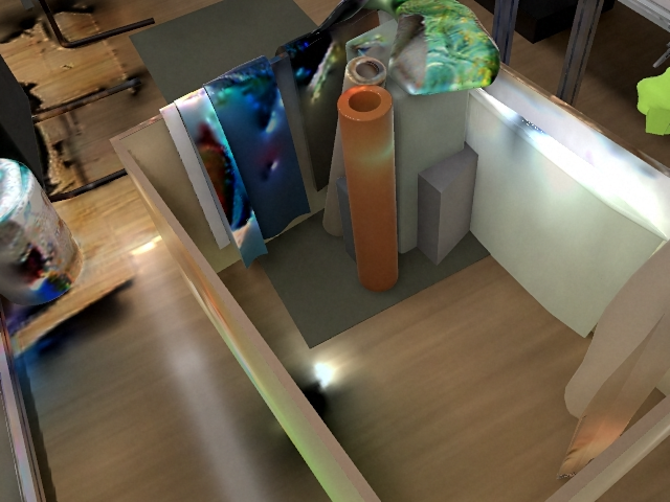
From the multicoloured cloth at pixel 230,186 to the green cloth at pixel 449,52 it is 0.5 metres.
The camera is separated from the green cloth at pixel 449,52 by 1.2 metres.
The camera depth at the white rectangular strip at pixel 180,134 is 1.3 metres.
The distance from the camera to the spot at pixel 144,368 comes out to 1.5 metres.
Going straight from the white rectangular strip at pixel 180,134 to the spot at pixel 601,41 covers 1.6 metres.
